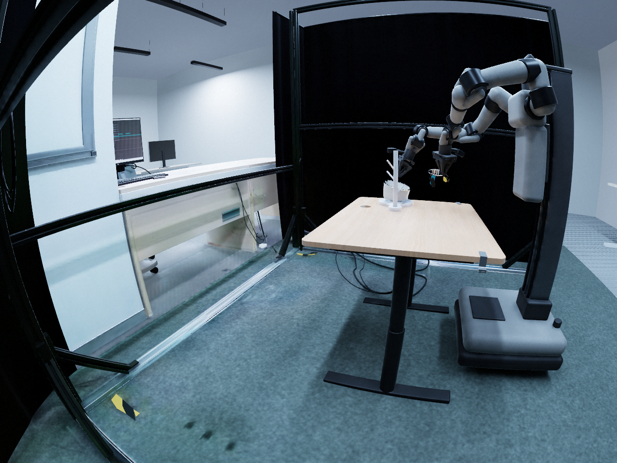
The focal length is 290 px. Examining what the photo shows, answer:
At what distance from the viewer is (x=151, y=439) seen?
725 millimetres

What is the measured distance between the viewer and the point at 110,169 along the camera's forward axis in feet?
3.885

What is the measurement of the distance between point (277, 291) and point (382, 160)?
1365 mm

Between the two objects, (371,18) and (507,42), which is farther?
(371,18)

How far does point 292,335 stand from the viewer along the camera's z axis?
1.356 m

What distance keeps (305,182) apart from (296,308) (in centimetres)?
143.7

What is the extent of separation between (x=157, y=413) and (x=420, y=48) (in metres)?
2.830

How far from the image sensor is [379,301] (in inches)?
64.02

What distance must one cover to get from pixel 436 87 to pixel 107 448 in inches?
110.80

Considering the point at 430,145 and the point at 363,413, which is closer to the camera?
the point at 363,413

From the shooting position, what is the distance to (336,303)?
164.0 cm

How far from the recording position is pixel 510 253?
2.045 meters

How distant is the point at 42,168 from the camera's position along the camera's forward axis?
33.56 inches

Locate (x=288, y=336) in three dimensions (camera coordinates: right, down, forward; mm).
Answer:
(-94, 505, 1353)

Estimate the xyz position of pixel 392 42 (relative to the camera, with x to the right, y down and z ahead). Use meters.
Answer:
(0.695, -1.572, 2.026)

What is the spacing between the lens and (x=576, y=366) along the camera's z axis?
33.54 inches

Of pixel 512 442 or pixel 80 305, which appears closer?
pixel 512 442
